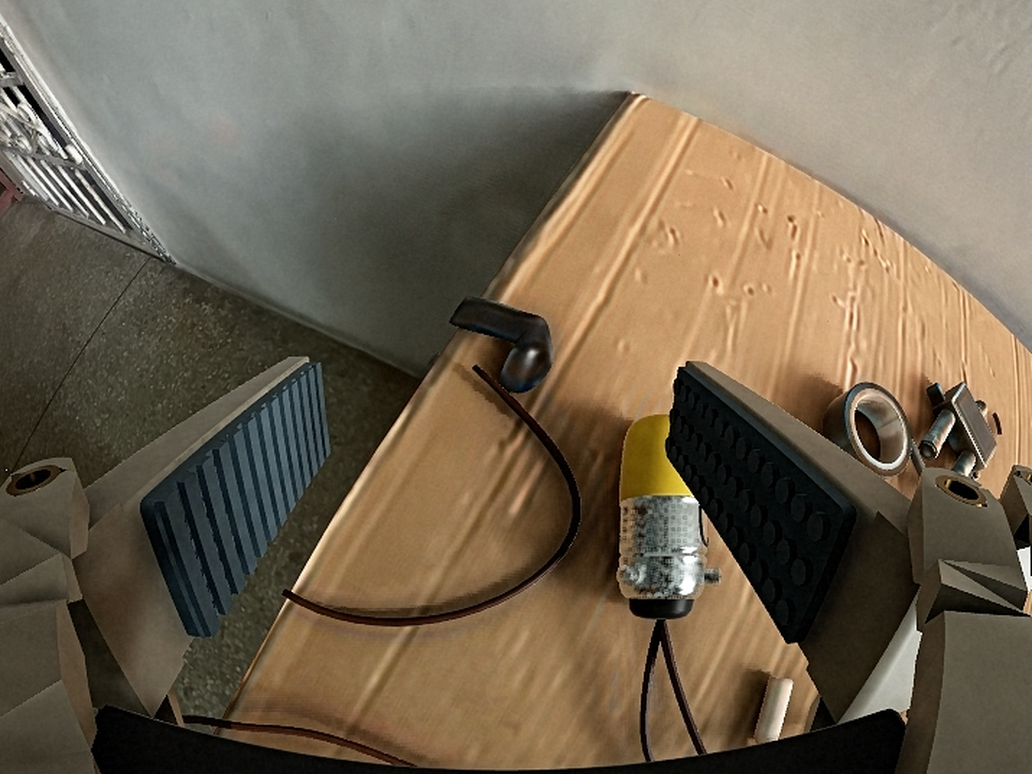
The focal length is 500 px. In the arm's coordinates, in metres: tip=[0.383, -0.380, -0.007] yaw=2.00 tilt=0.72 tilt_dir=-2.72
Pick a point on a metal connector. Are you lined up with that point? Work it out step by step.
Metal connector: at (977, 436)
Spot straight below the gripper: (493, 481)
Offset right in the image ~ 0.239 m
Offset up in the image ~ 0.014 m
Image right, in the arm's axes = (cos(yaw), sin(yaw)) = (cos(2.00), sin(2.00)) = (-0.416, 0.909)
Image up, in the arm's axes = (-sin(yaw), cos(yaw)) = (-0.909, -0.416)
Move = offset right * image right + offset up * image up = 0.239 * (-0.416, 0.909) + 0.014 * (-0.909, -0.416) = (-0.112, 0.211) m
Target = tip + move = (0.383, -0.380) + (-0.112, 0.211) = (0.271, -0.169) m
Length of the move = sqrt((-0.112)**2 + 0.211**2) = 0.239 m
Lined up (within 0.02 m)? 0.239 >= 0.02, so no
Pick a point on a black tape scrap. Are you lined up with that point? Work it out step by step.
Black tape scrap: at (536, 366)
Spot straight below the gripper: (493, 481)
Offset right in the image ~ 0.015 m
Offset up in the image ~ 0.040 m
Image right, in the arm's axes = (cos(yaw), sin(yaw)) = (cos(2.00), sin(2.00)) = (-0.416, 0.909)
Image up, in the arm's axes = (-sin(yaw), cos(yaw)) = (-0.909, -0.416)
Move = offset right * image right + offset up * image up = 0.015 * (-0.416, 0.909) + 0.040 * (-0.909, -0.416) = (-0.043, -0.003) m
Target = tip + move = (0.383, -0.380) + (-0.043, -0.003) = (0.340, -0.383) m
Length of the move = sqrt((-0.043)**2 + (-0.003)**2) = 0.043 m
Lined up (within 0.02 m)? 0.043 >= 0.02, so no
